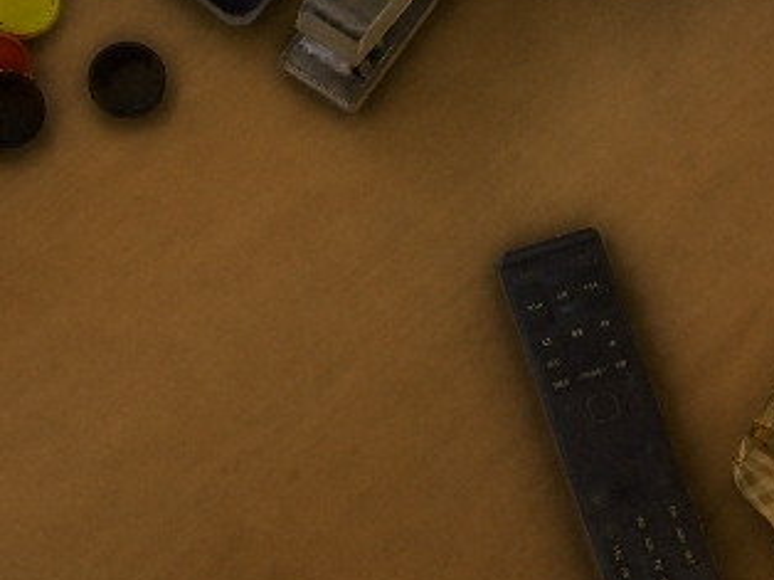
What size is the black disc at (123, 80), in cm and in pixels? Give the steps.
Real size ≈ 3.2 cm
Opposite edges: (88, 80), (167, 80)
Size in pixels = 167 − 88 = 79 px
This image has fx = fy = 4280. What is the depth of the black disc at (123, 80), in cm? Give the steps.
Depth = focal length × real size / size in pixels = 4280 × 3.2 / 79 = 173.4 cm
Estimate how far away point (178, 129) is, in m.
1.758
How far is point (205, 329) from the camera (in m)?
1.737
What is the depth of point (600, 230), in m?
1.764
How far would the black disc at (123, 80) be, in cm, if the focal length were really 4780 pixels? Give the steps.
Depth = focal length × real size / size in pixels = 4780 × 3.2 / 79 = 193.6 cm
